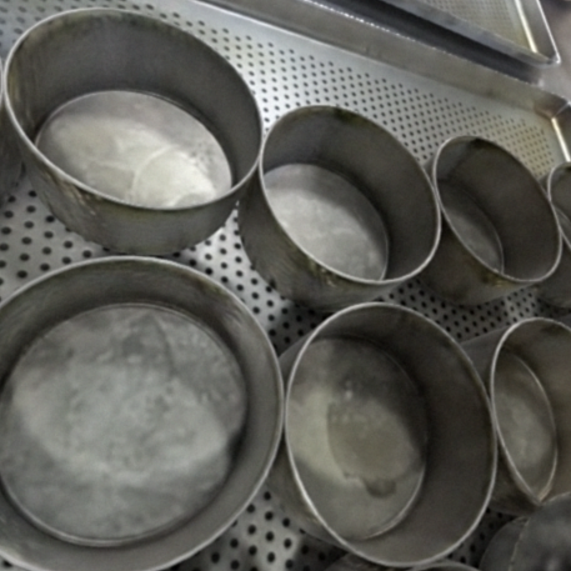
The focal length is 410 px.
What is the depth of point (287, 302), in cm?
14.0
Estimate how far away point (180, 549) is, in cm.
8.3
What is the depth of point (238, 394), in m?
0.121
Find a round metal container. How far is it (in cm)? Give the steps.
Pixel: (81, 106)
Opposite edges: (67, 228), (178, 26)
Size in the image = sqrt((178 - 67)^2 + (228 - 26)^2) = 230 px
True size: about 7.0 cm
Depth = focal length * true size / size in the image = 410 * 7.0 / 230 = 12.5 cm
